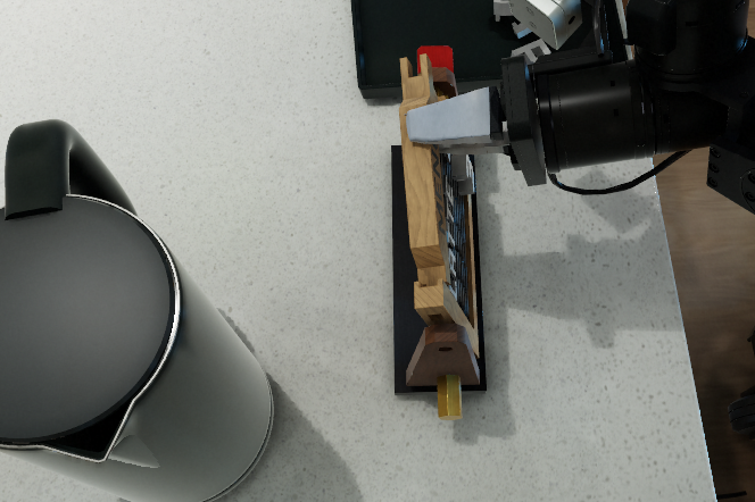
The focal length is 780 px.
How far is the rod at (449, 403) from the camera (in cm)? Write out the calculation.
Physical size: about 3.2 cm
Edge pixels: (448, 374), (450, 420)
Size in the image = sqrt((450 - 448)^2 + (420 - 374)^2) = 46 px
Distance from the camera = focal length * physical size / size in the image = 780 * 3.2 / 46 = 54.3 cm
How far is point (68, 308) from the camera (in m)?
0.361
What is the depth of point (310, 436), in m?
0.585
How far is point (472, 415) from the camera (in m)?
0.592
